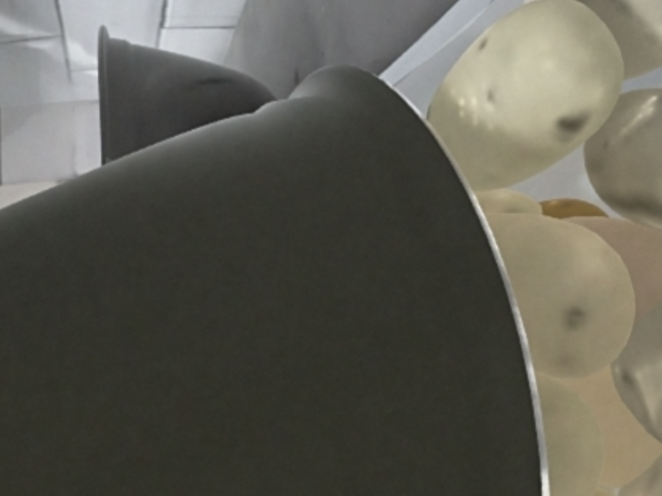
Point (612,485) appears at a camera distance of 11.6 cm.
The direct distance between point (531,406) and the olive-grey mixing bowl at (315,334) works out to 3.5 cm.
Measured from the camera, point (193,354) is 9.3 cm away.
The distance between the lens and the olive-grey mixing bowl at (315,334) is 9.4 cm.
